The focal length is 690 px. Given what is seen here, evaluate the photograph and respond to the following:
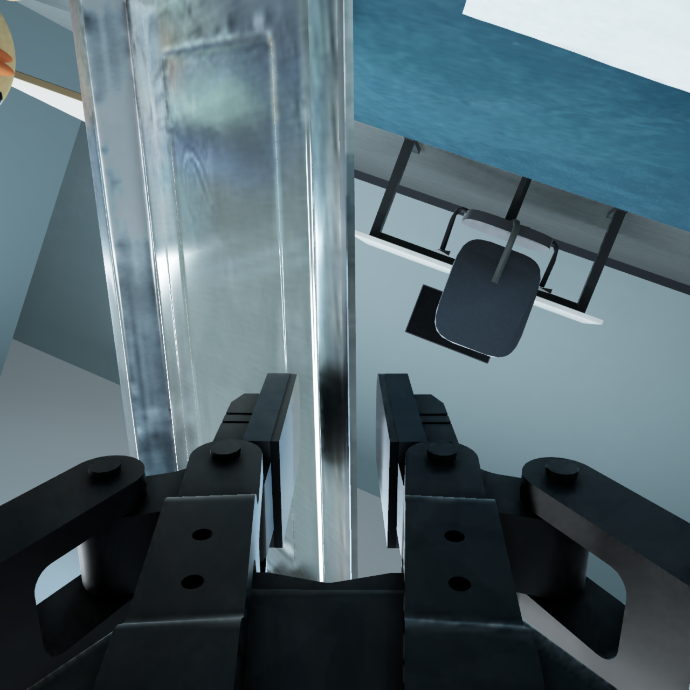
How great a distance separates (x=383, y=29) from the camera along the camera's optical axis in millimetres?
560

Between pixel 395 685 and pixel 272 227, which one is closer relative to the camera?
pixel 395 685

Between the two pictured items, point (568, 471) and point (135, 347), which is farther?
point (135, 347)

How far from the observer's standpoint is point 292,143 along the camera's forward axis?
0.162 metres

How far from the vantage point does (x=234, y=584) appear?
0.076m

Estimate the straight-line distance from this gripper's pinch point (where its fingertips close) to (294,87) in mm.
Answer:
77

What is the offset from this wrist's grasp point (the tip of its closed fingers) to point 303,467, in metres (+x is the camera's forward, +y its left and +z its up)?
(0.039, 0.010, -0.016)

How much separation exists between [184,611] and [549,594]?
0.063 meters

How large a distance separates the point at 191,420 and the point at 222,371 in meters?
0.049

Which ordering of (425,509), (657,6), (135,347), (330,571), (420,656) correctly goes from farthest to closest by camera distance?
(657,6) > (135,347) > (330,571) > (425,509) > (420,656)

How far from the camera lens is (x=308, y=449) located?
0.615ft

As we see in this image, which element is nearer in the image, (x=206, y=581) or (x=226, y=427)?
(x=206, y=581)

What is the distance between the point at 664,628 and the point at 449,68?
1.892 ft

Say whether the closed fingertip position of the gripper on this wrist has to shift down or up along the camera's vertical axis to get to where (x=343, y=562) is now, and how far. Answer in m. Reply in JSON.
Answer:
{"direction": "down", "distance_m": 0.029}

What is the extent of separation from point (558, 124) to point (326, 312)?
57.2cm

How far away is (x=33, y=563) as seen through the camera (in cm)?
9.2

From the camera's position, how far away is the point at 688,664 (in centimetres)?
8.5

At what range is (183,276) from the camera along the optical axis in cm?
24.8

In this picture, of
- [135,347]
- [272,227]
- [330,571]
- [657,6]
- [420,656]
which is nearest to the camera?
[420,656]

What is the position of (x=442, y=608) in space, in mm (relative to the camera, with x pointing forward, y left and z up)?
(72, -10, -28)

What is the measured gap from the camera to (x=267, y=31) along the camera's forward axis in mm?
162

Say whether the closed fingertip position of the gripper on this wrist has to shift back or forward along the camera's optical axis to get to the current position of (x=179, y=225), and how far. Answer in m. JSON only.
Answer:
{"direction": "forward", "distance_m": 0.089}

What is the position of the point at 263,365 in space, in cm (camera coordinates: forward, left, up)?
(20.3, 2.4, -0.6)

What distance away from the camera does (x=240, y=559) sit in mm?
80

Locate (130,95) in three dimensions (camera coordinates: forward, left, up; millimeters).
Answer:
(253, 79, 92)

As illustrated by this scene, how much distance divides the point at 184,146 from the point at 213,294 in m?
0.048

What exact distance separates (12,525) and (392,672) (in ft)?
0.185
